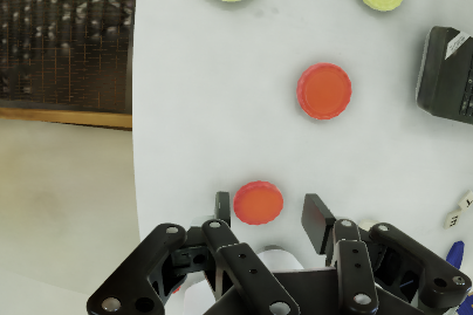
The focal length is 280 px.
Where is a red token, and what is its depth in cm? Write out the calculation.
Pixel: (255, 198)
Edge pixels: (233, 203), (283, 203)
Size in pixels = 283 - 233 = 50 px
Actual size ≈ 3.2 cm
Depth = focal length × actual size / size in pixels = 280 × 3.2 / 50 = 17.9 cm
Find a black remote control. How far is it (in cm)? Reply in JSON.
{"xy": [447, 64], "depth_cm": 11.9}
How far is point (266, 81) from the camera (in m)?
0.15
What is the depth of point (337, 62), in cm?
14.3
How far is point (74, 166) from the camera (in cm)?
57.8
